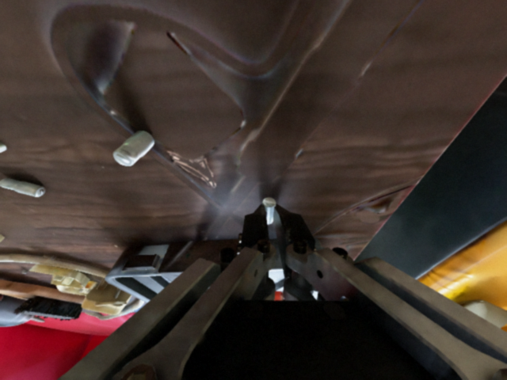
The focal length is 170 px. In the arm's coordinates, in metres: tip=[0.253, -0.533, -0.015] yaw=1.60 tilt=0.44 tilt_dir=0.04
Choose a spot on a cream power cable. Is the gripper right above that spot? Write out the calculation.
Cream power cable: at (61, 261)
Going straight down, the gripper lands at: (266, 192)
Offset right in the image ≈ -0.233 m
Offset up in the image ≈ -0.086 m
Image right, in the arm's axes = (cos(yaw), sin(yaw)) = (cos(1.60), sin(1.60)) = (-0.029, 1.000)
Image up, in the arm's axes = (-sin(yaw), cos(yaw)) = (-1.000, -0.029)
Move = offset right × image right + offset up × image up = -0.233 × (-0.029, 1.000) + (-0.086) × (-1.000, -0.029) = (0.093, -0.231) m
New position = tip + move = (0.253, -0.533) + (0.093, -0.231) = (0.346, -0.764) m
Distance to move = √(0.093² + (-0.231)²) = 0.249 m
Lined up (within 0.02 m)? 0.249 ≥ 0.02, so no
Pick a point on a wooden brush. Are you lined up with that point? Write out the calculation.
Wooden brush: at (62, 304)
Going straight down, the gripper lands at: (266, 192)
Offset right in the image ≈ -0.314 m
Offset up in the image ≈ -0.207 m
Image right, in the arm's axes = (cos(yaw), sin(yaw)) = (cos(1.60), sin(1.60)) = (-0.029, 1.000)
Image up, in the arm's axes = (-sin(yaw), cos(yaw)) = (-1.000, -0.029)
Move = offset right × image right + offset up × image up = -0.314 × (-0.029, 1.000) + (-0.207) × (-1.000, -0.029) = (0.216, -0.308) m
New position = tip + move = (0.253, -0.533) + (0.216, -0.308) = (0.469, -0.841) m
Distance to move = √(0.216² + (-0.308)²) = 0.376 m
Lined up (within 0.02 m)? 0.376 ≥ 0.02, so no
